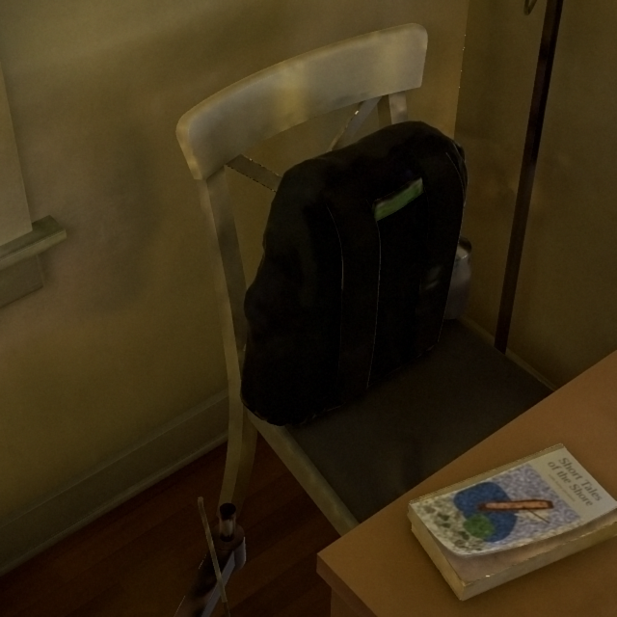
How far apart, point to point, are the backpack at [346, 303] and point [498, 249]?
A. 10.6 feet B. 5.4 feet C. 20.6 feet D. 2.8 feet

D

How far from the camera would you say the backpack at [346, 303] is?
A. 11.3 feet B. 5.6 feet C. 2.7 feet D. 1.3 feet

B

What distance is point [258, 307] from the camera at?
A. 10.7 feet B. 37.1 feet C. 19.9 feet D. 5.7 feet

D

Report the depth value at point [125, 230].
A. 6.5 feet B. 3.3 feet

A

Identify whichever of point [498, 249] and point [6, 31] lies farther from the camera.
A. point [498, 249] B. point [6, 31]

A

